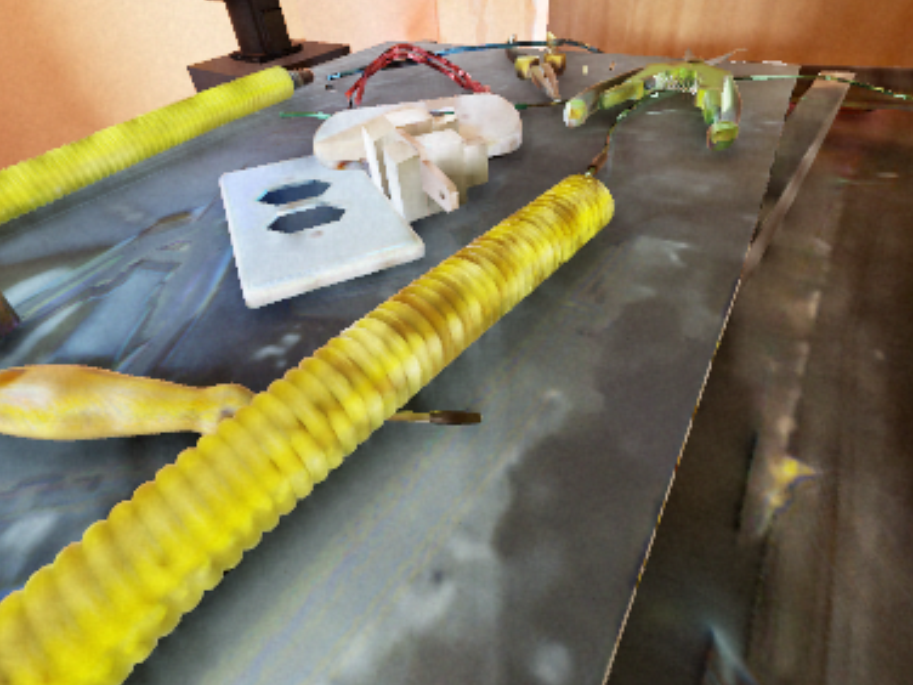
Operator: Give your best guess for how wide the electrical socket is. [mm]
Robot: 57
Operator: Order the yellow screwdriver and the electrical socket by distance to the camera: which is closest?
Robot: yellow screwdriver
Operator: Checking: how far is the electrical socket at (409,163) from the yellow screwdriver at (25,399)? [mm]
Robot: 149
